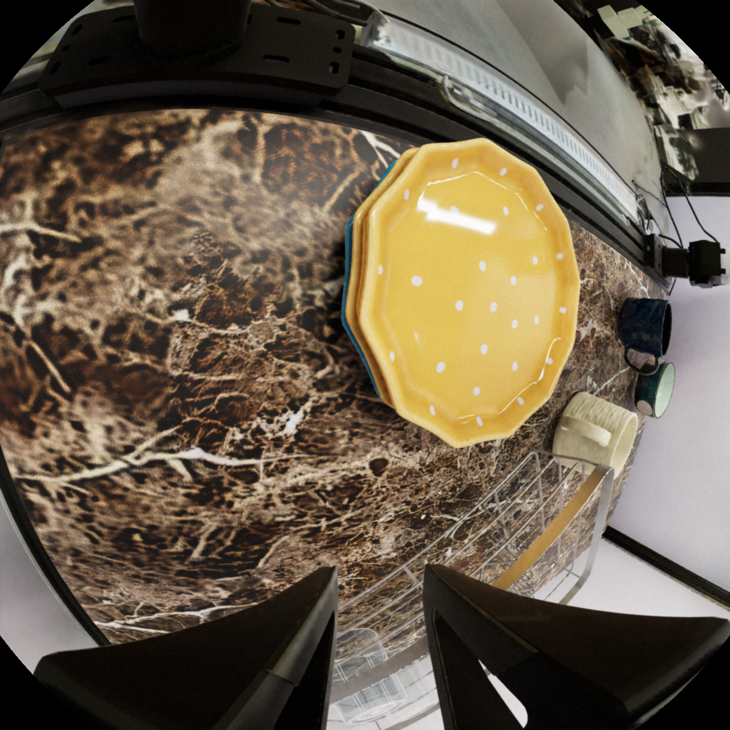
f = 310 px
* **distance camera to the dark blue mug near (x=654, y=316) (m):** 0.31
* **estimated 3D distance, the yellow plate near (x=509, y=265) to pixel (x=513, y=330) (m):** 0.05
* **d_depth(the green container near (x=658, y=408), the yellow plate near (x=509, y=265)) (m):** 0.24
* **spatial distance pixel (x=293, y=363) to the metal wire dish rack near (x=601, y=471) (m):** 0.26
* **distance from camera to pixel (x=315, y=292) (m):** 0.18
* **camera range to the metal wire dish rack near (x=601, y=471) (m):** 0.20
